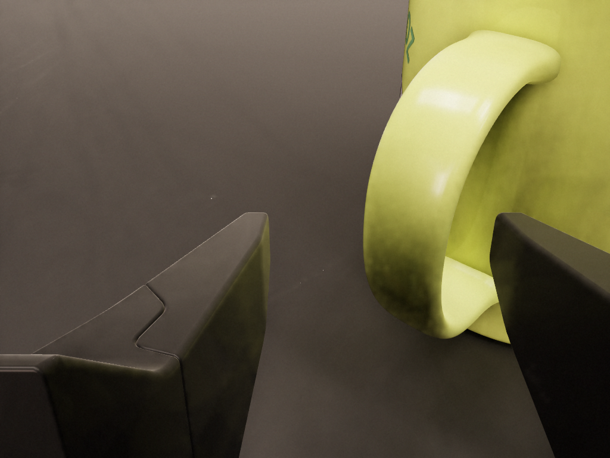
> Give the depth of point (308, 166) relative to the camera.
0.231 m
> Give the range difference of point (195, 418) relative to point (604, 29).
-0.042 m
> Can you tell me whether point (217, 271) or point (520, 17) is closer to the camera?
point (217, 271)
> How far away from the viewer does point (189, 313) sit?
0.068 m
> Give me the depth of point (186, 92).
0.281 m
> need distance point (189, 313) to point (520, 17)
0.085 m
